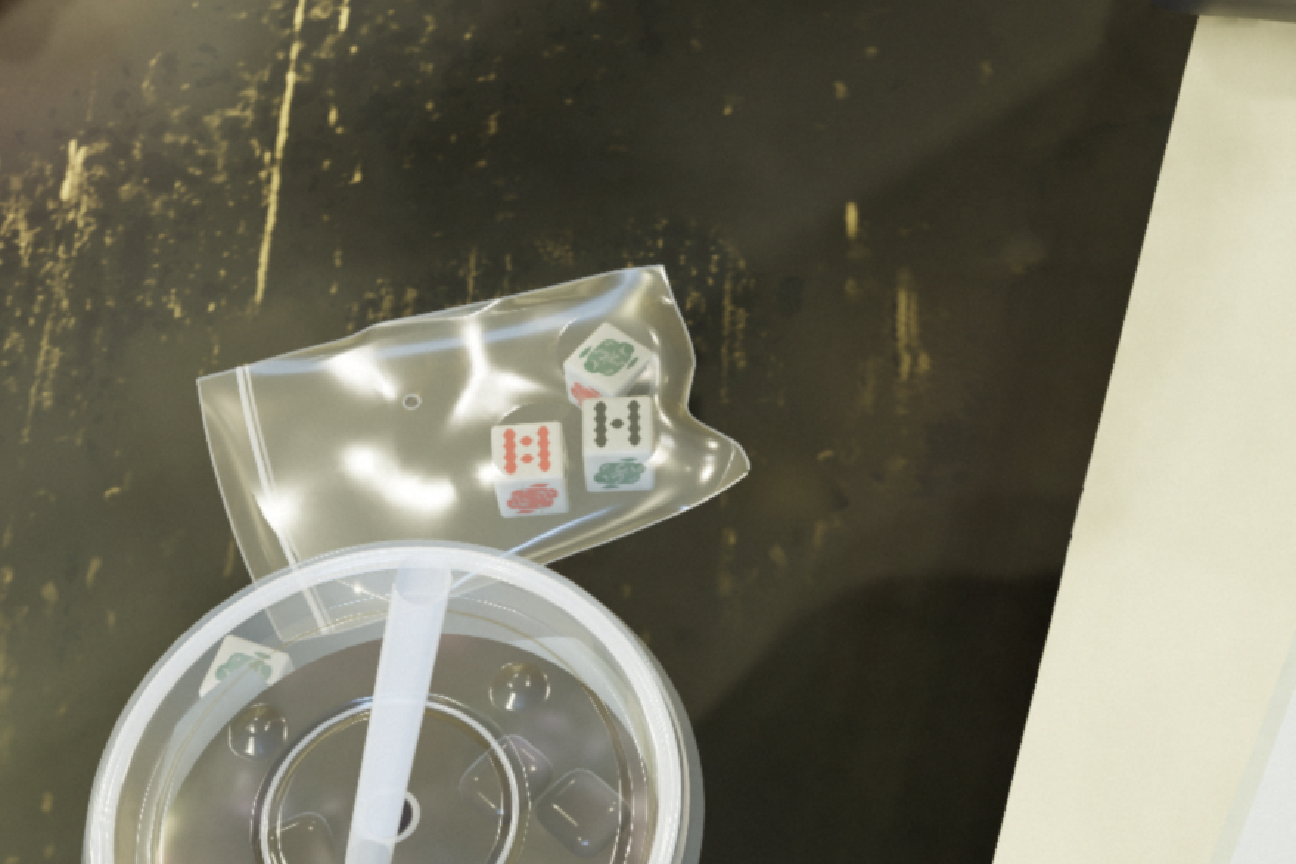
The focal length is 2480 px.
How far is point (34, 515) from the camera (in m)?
0.584
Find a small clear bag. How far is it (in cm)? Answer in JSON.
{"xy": [528, 471], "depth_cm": 55.7}
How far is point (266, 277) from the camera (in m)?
0.613
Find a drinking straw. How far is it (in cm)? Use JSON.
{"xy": [423, 603], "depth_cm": 31.3}
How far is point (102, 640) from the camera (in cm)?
56.5
